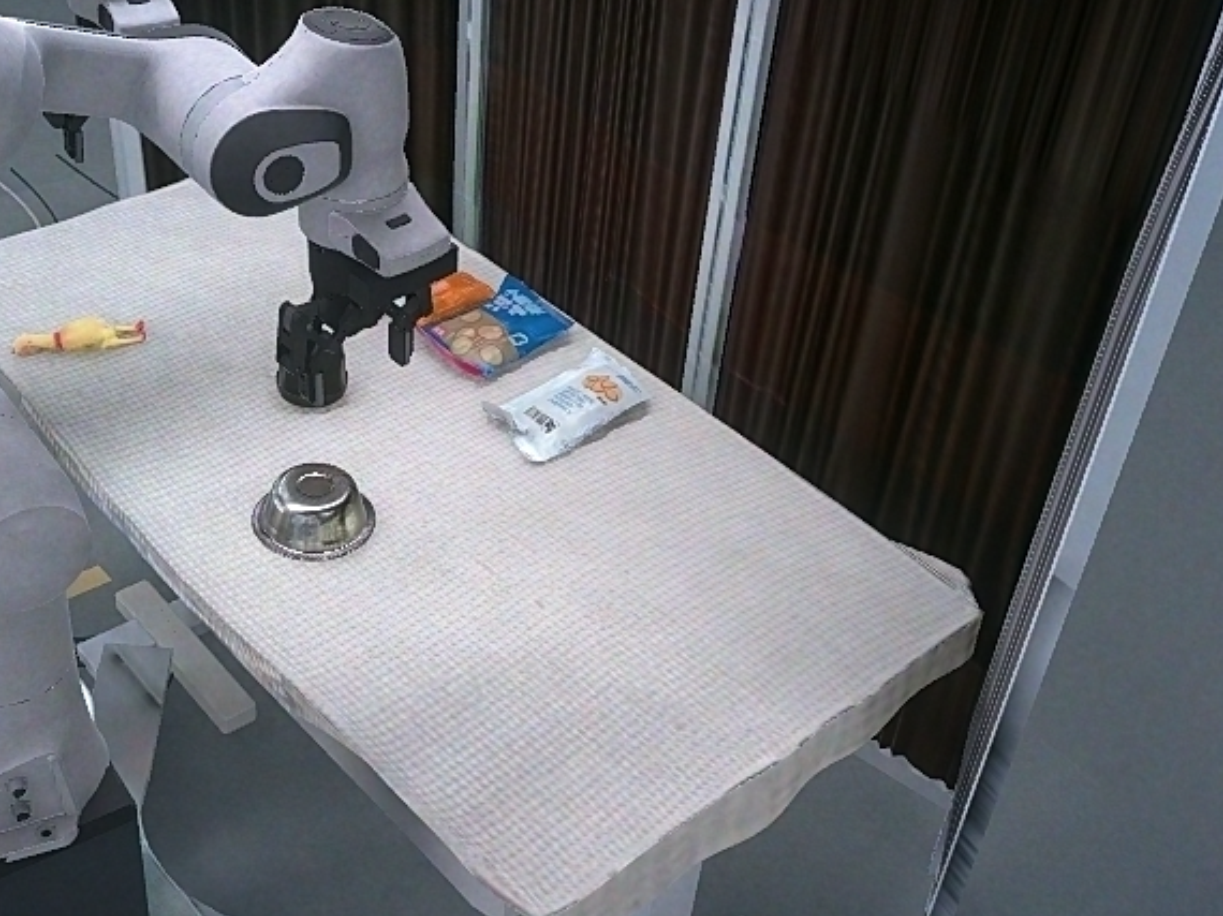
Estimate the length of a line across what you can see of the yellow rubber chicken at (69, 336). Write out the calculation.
Actual size ≈ 14.7 cm
Edge pixels: (15, 342), (143, 329)
Size in the image = √((143 - 15)² + (342 - 329)²) = 129 px
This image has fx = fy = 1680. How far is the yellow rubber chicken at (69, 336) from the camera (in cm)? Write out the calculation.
Distance from the camera = focal length × actual size / size in the image = 1680 × 14.7 / 129 = 191.4 cm
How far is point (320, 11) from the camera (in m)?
1.253
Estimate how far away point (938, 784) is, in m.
2.307
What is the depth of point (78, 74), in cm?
121.2
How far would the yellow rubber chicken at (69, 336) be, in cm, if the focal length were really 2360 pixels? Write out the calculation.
Distance from the camera = focal length × actual size / size in the image = 2360 × 14.7 / 129 = 268.9 cm
